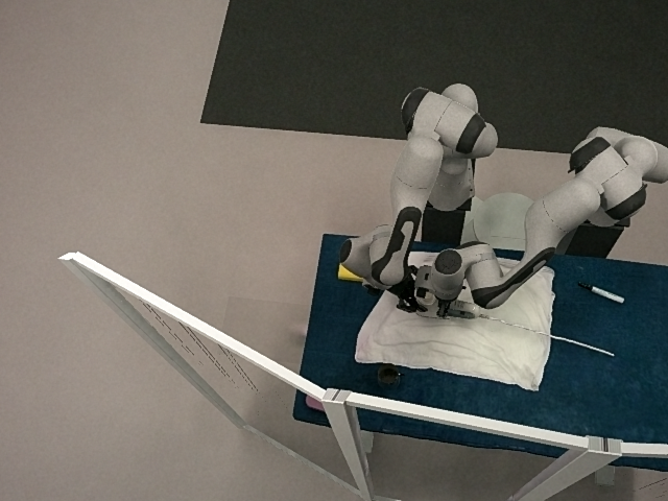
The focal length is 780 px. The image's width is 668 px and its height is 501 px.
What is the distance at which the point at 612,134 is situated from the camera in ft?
7.156

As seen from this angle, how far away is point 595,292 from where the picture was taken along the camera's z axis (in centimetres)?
240.3

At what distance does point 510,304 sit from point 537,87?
1.500 meters

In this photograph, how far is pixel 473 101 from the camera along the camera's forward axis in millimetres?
1989

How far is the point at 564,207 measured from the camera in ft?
6.169

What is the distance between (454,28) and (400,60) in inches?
12.19

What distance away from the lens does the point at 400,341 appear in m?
2.396

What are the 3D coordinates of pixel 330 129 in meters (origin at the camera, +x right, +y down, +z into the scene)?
(-0.017, -0.547, 3.547)

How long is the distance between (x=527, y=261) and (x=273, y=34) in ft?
7.378

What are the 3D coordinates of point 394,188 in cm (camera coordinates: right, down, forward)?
(15.2, -15.7, 197.8)

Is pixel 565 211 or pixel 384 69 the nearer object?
pixel 565 211

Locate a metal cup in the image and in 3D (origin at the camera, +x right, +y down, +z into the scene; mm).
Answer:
(386, 370), at (160, 362, 2366)

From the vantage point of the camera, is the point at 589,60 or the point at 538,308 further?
the point at 589,60

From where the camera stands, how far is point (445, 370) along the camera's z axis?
7.711 ft

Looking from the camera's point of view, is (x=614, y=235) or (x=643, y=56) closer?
(x=614, y=235)

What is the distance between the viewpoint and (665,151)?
2139mm

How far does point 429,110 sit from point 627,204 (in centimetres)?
52.9

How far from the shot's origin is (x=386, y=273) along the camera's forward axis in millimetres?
2060
